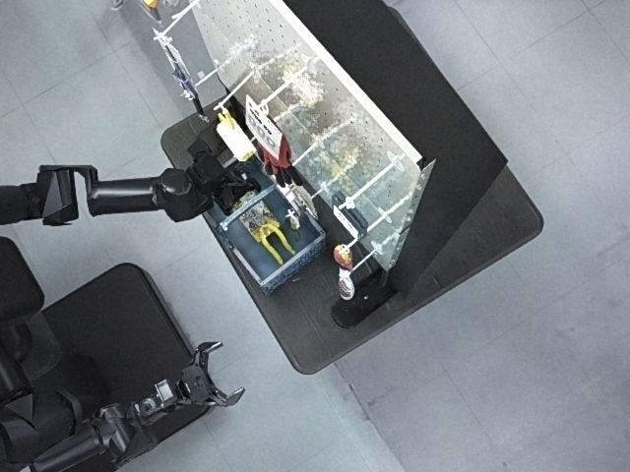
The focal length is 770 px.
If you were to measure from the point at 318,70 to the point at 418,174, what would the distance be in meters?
0.195

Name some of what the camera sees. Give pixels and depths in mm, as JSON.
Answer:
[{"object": "yellow handled pliers", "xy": [265, 219], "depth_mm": 1919}, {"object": "yellow handled paint roller", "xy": [246, 150], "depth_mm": 1513}]

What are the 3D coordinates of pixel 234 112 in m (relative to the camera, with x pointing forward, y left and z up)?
(2.011, 0.210, 0.323)

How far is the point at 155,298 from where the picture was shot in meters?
2.529

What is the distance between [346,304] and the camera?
1.950m

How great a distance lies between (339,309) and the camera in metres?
1.948

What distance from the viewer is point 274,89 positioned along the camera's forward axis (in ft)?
4.416

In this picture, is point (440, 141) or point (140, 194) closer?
point (440, 141)

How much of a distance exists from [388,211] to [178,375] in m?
1.431

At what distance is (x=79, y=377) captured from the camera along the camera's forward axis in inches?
88.91

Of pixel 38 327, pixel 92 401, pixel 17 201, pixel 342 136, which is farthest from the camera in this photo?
pixel 92 401

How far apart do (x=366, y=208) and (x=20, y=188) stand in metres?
0.734

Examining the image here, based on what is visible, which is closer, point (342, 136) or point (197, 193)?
point (342, 136)

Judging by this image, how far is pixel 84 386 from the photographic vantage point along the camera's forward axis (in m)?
2.248

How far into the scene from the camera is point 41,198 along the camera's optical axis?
1.629 metres

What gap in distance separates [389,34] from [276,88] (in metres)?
0.372

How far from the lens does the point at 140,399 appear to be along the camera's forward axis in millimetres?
2465

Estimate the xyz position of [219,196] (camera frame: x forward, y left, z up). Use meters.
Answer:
(1.820, 0.227, 0.094)
